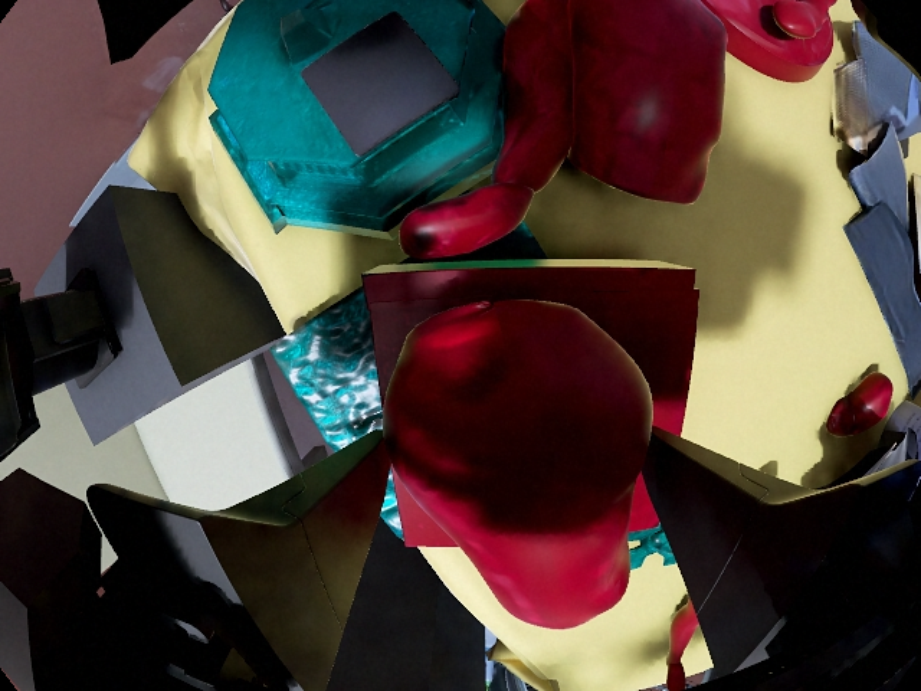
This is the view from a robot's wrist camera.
### How long is a straight line from the fingertips to the dark blue-grey scrap at [890, 285] (centimetres)? Round it.
approx. 29 cm

### Would you say the dark grey rectangular slab is less than 20 cm from the gripper's fingertips? True or false?
true

### The blue-grey scrap at [865, 186], relative to the gripper: left side or right side?
right

